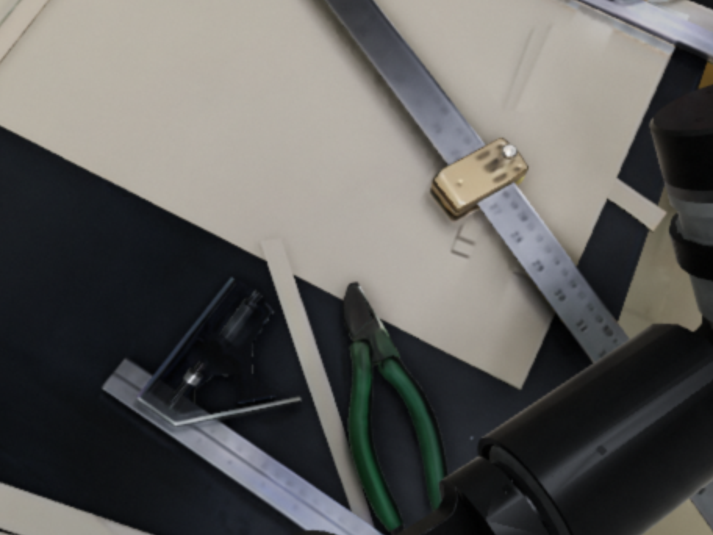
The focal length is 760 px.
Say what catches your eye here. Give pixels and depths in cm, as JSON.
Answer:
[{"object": "long steel ruler", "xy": [498, 172], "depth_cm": 54.9}, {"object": "long cream strip", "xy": [86, 531], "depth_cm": 49.0}, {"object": "green handled pliers", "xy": [369, 335], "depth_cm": 52.2}]

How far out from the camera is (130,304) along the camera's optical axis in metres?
0.543

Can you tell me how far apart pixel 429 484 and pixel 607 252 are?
21.5 cm

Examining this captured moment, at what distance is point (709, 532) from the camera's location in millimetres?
1271

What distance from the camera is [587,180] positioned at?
0.572m

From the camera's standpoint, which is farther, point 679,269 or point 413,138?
point 679,269

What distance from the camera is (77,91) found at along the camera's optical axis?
595mm

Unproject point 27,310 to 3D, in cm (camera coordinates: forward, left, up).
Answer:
(54.2, 23.1, -3.0)

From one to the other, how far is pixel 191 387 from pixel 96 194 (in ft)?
0.549

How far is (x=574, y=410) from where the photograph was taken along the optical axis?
32.8cm

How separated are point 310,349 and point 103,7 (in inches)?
13.13

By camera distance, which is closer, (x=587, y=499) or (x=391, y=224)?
(x=587, y=499)

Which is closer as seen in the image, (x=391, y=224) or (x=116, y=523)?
(x=116, y=523)

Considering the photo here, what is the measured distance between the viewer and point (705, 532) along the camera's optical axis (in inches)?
50.02

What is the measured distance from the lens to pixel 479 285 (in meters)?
0.545

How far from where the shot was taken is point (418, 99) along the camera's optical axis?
577mm

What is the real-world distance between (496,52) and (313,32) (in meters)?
0.150

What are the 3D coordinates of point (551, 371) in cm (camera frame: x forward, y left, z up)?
(52.8, -13.6, -7.3)
